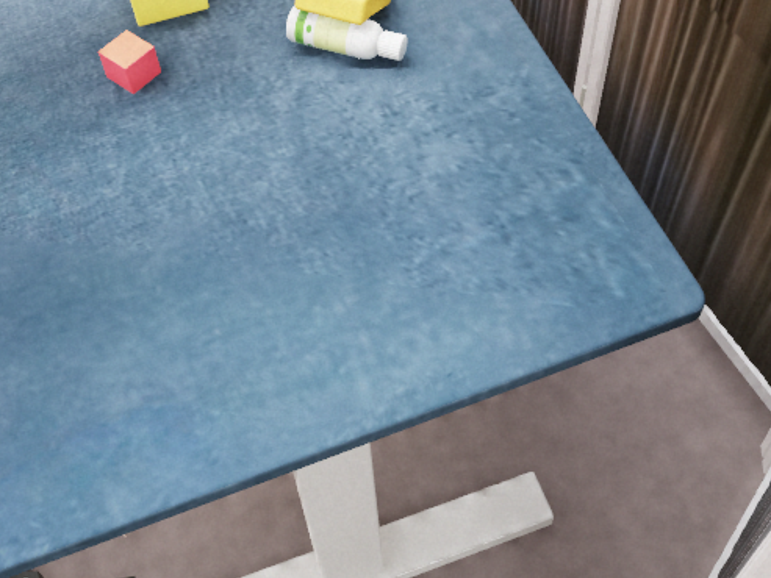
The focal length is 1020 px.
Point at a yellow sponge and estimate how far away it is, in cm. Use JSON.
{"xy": [351, 3], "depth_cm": 93.8}
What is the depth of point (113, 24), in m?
1.023
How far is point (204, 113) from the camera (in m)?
0.943
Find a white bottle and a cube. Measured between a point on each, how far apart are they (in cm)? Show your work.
White bottle: at (329, 30), depth ≈ 96.0 cm
Cube: at (119, 61), depth ≈ 94.0 cm
Offset across the image ≈ 19.3 cm
Depth offset = 96.0 − 94.0 = 2.0 cm
Straight-line distance = √(offset across the image² + depth offset²) = √(19.3² + 2.0²) = 19.4 cm
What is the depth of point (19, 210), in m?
0.879
